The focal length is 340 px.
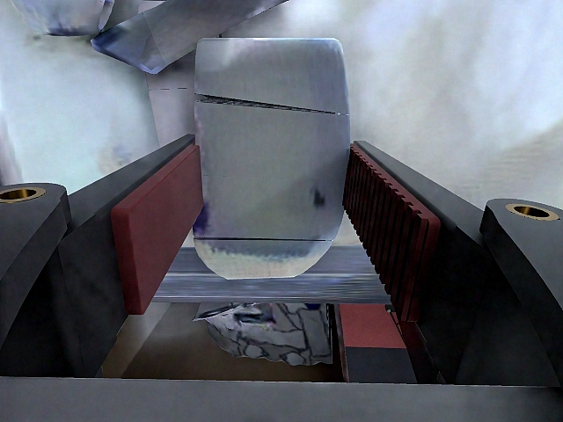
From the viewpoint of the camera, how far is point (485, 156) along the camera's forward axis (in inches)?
4.91

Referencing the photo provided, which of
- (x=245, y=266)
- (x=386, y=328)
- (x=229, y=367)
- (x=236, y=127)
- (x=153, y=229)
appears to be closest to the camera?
(x=153, y=229)

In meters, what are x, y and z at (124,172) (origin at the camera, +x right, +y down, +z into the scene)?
(-0.033, -0.008, 0.072)

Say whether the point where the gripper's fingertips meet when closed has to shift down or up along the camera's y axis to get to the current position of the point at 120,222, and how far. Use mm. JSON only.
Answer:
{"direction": "down", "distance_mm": 17}

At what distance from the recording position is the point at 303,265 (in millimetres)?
132

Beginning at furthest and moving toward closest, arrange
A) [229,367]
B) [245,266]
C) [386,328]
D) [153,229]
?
[386,328] > [229,367] > [245,266] > [153,229]

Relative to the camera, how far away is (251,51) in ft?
0.33

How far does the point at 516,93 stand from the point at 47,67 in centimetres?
17.1

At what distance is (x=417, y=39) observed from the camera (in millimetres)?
114

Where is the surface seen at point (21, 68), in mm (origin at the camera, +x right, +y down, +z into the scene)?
(-101, -55, 132)

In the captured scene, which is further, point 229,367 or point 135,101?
point 229,367

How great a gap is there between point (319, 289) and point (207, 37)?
11.4cm

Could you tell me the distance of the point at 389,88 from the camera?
0.394 ft

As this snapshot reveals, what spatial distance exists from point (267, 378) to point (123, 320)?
0.58 m

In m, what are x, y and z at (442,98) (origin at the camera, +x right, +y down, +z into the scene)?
(0.056, -0.039, 0.119)

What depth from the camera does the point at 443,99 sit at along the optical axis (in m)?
0.12

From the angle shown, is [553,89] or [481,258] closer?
[481,258]

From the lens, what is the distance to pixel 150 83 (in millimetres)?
119

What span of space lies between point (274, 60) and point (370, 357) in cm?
114.7

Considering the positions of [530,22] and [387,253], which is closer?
[387,253]

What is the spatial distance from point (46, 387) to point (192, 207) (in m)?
0.08

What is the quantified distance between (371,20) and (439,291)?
0.312 feet

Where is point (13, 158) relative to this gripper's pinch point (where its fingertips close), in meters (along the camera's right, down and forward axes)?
(-0.113, -0.007, 0.022)

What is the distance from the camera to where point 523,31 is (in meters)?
0.11

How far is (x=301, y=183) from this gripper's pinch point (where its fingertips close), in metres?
0.01

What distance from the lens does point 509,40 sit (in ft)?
0.36

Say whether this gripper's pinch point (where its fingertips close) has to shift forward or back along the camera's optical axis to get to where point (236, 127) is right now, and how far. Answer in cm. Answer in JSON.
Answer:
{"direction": "back", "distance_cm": 2.0}
